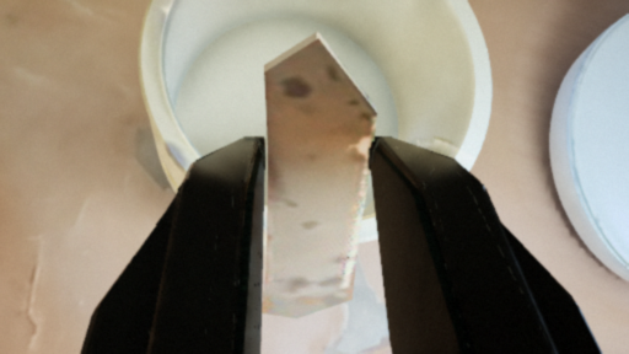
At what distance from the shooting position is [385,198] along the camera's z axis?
0.290 feet

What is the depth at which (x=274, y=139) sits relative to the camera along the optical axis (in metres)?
0.097

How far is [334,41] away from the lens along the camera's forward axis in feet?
0.815

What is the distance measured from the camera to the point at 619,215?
0.231 m

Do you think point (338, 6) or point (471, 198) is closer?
point (471, 198)

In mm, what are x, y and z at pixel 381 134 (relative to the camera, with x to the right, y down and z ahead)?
(26, -17, 245)

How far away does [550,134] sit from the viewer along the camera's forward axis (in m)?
0.253

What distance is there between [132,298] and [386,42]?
0.186m

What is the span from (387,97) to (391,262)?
170 mm

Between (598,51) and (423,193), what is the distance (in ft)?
0.655

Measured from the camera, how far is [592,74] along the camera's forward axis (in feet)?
0.774

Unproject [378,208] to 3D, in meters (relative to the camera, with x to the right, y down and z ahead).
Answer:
(0.010, 0.005, 0.094)

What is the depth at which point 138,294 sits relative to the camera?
0.214ft

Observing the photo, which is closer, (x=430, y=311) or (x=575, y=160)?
(x=430, y=311)

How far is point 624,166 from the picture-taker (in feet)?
0.764

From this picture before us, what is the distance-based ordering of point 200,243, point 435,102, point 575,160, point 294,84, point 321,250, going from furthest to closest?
point 575,160 > point 435,102 > point 321,250 > point 294,84 > point 200,243

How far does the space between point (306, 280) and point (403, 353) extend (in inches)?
2.43
